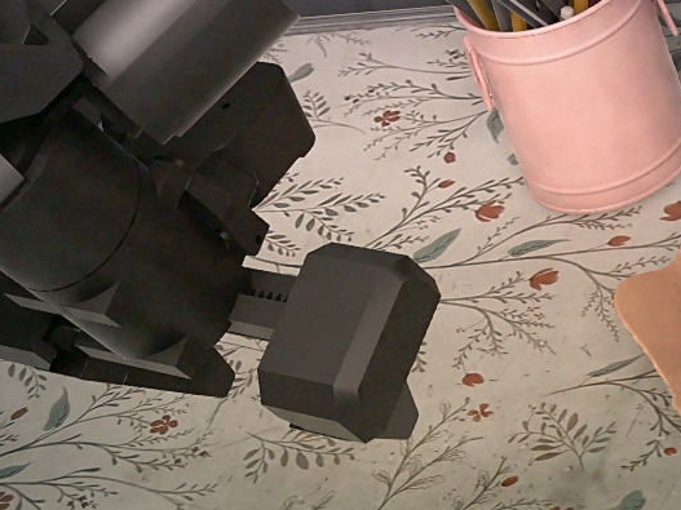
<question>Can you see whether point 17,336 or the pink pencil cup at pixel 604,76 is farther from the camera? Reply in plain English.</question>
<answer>The pink pencil cup at pixel 604,76 sits farther back.</answer>
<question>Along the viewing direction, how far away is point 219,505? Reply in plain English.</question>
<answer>1.375 meters, roughly.</answer>
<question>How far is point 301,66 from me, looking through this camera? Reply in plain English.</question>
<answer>I'd say 1.670 meters.</answer>
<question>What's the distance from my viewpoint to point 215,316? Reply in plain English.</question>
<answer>0.982 meters from the camera.</answer>
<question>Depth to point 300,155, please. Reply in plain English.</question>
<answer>It's about 1.010 meters away.</answer>
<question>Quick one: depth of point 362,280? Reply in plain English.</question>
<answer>It's 0.954 meters away.</answer>
